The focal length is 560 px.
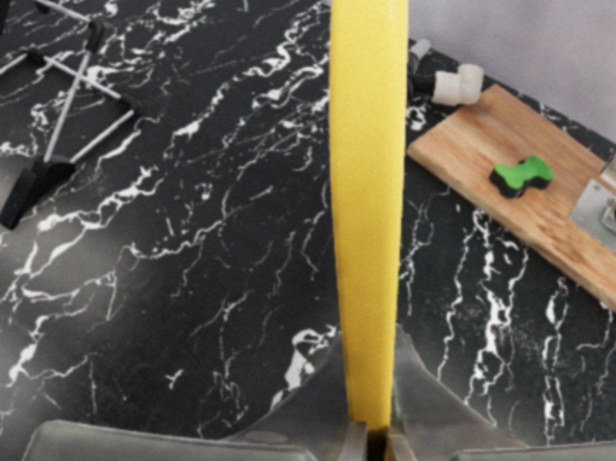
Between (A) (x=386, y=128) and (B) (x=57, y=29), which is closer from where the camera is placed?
(A) (x=386, y=128)

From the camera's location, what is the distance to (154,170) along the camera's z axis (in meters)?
0.467

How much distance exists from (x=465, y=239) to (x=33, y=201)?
0.373 metres

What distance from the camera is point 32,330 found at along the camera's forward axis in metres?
0.349

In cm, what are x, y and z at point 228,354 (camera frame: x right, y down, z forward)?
(-5.5, 8.5, 37.6)

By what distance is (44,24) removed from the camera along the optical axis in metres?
0.563

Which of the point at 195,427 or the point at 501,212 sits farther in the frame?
the point at 501,212

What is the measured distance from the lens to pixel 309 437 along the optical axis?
0.246 ft

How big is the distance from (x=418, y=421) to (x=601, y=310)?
478mm

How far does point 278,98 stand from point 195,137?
4.32 inches

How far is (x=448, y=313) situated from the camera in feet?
1.448

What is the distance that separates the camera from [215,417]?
34.5 centimetres

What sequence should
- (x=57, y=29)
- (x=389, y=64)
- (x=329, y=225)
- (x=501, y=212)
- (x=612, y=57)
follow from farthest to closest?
(x=612, y=57), (x=57, y=29), (x=501, y=212), (x=329, y=225), (x=389, y=64)

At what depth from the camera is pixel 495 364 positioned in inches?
16.44

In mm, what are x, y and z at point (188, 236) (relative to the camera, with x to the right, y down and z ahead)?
(-93, 5, 432)

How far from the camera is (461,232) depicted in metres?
0.506

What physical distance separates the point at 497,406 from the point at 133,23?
54.8 centimetres
